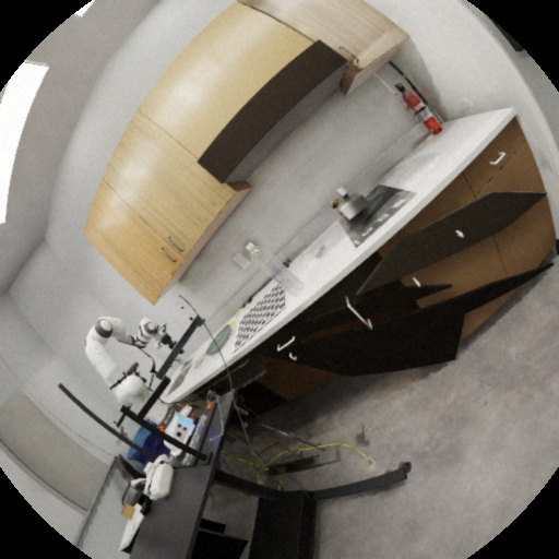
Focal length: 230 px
The estimated depth of the wall cupboard seen at [238, 188] from the camera is 106.8cm.
Out of pixel [123, 128] and the cabinet door seen at [179, 186], closest to the camera is the cabinet door seen at [179, 186].
From the cabinet door seen at [179, 186] to the dark flat panel seen at [388, 199] it is 97.5cm.
In the depth comparison of pixel [260, 204] and pixel [215, 307], the closer one is pixel [260, 204].
The distance between the camera and the dark flat panel seen at [388, 199] comes out to 88.6cm.
Straight-line distance, pixel [314, 202] to the wall cupboard seen at [238, 188]: 47.4cm.
A straight line from the checkerboard calibration board seen at [277, 299] to pixel [64, 186] would be 225.1cm long.
Along the camera's viewing axis, pixel [356, 119] is 105.1cm out.
